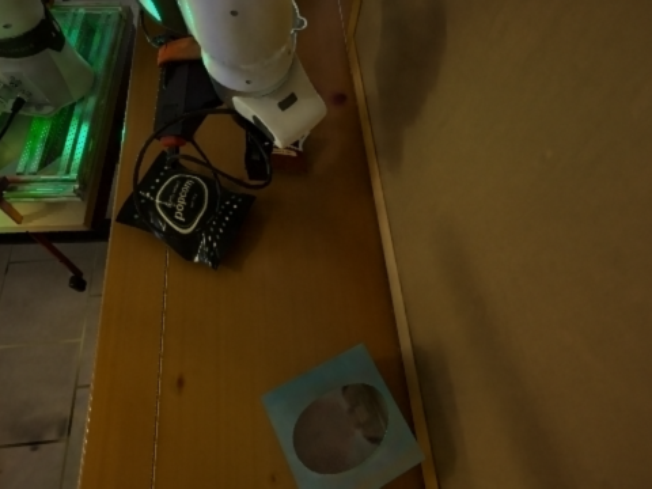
**Measure point [433, 306] to the blue tissue box located at [363, 432], straight line.
A) 152mm
B) 283mm**
A) 152mm

**Compare the blue tissue box located at [363, 432] with point [488, 404]: which one is closer to the camera?
A) the blue tissue box located at [363, 432]
B) point [488, 404]**
B) point [488, 404]

**Compute the norm of the vector from point [34, 390] to point [235, 110].
A) 2723mm
B) 954mm
C) 1353mm
D) 1919mm**
C) 1353mm

**Give me the range from the camera to point [364, 315].
A) 532mm
B) 1922mm
C) 1011mm
D) 280mm**
A) 532mm

**nearer the camera? point [34, 390] or point [584, 6]
A) point [584, 6]
B) point [34, 390]**
A) point [584, 6]

**From the camera's point of view, which is nearer: point [640, 79] or point [433, 306]?
A) point [433, 306]
B) point [640, 79]**
B) point [640, 79]

**Estimate the real-world distance between point [584, 6] and point [640, 79].
A) 105mm
B) 59mm
C) 329mm
D) 186mm**
B) 59mm

**distance from camera to point [235, 110]?
A) 1074mm
B) 259mm
C) 417mm
D) 669mm**
C) 417mm

